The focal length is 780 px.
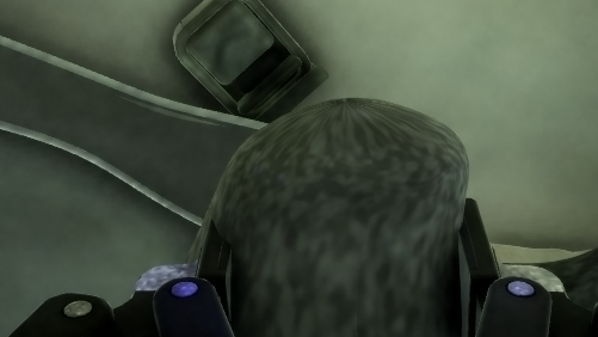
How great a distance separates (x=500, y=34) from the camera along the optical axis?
34.4 cm

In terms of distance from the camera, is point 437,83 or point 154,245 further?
point 437,83

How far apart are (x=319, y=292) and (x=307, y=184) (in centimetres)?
2.2

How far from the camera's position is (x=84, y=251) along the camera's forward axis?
11.19 inches

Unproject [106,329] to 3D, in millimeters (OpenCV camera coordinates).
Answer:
(-34, 29, 140)

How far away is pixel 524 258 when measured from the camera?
0.352 m

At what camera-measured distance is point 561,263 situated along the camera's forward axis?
0.215 m

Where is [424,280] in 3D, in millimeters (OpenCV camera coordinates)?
(26, 23, 161)

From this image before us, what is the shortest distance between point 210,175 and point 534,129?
0.538 feet

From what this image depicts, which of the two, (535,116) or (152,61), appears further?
(535,116)

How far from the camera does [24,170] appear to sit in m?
0.281

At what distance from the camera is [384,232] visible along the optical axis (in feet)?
0.522

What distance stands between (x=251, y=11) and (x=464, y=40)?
0.098m

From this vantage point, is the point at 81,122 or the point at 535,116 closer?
the point at 81,122

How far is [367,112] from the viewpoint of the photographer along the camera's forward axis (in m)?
0.174

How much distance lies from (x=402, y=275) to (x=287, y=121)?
0.044 meters

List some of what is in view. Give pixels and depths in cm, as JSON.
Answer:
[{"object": "small rectangular holder", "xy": [270, 79], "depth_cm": 31.3}]

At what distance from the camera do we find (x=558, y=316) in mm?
146
